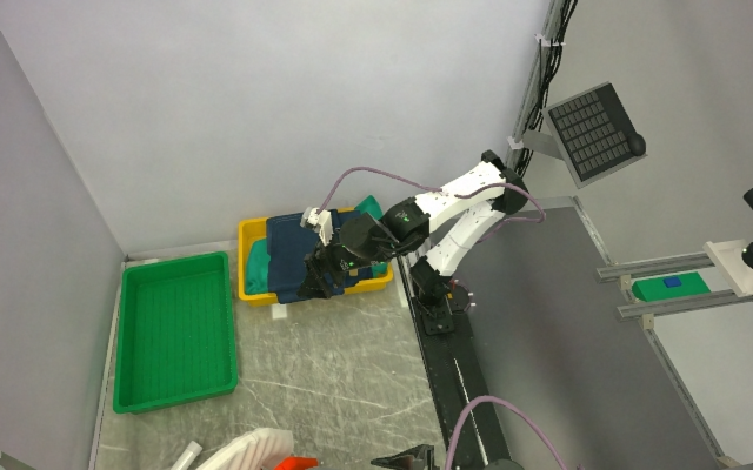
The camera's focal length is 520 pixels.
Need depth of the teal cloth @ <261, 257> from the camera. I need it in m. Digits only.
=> 1.3
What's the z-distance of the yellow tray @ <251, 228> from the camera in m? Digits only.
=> 1.4
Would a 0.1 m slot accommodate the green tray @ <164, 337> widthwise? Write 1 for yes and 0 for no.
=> 0
